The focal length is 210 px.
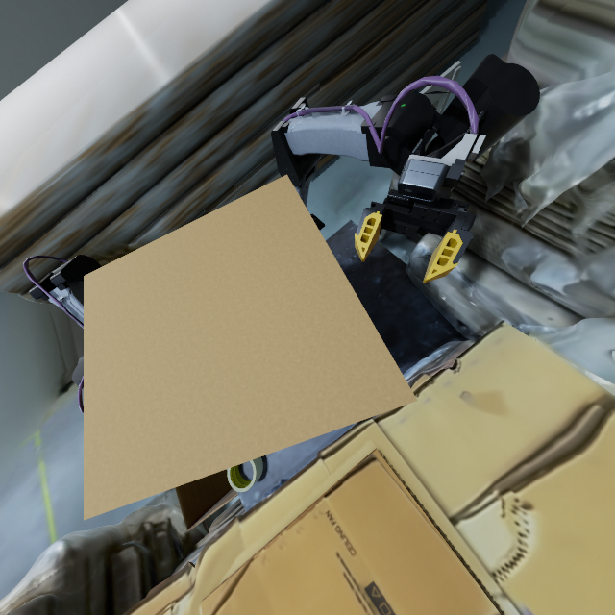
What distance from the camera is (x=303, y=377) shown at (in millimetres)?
205

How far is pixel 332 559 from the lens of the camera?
39.1cm

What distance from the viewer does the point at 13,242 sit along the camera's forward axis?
1.01 meters

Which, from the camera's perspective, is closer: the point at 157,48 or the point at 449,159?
the point at 449,159

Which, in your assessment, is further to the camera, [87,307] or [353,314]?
[87,307]

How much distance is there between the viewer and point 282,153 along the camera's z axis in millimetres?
423

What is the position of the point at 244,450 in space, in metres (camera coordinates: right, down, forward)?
(-0.060, 0.137, 0.198)

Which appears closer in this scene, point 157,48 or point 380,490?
point 380,490

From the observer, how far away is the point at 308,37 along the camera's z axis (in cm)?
115.2

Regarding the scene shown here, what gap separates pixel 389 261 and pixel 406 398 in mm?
656

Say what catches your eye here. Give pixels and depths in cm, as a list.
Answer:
- closed carton [217,368]: 22.9 cm
- clear tape roll [245,484]: 61.8 cm

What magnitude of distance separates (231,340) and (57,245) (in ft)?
5.25

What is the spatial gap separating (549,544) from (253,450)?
531mm

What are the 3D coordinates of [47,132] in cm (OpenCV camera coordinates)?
(-140.1, -94.5, 110.9)

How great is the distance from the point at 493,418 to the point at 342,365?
42.9cm

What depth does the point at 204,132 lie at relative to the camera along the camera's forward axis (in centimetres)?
116.5

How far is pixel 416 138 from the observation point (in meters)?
0.28

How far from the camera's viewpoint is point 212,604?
0.41 meters
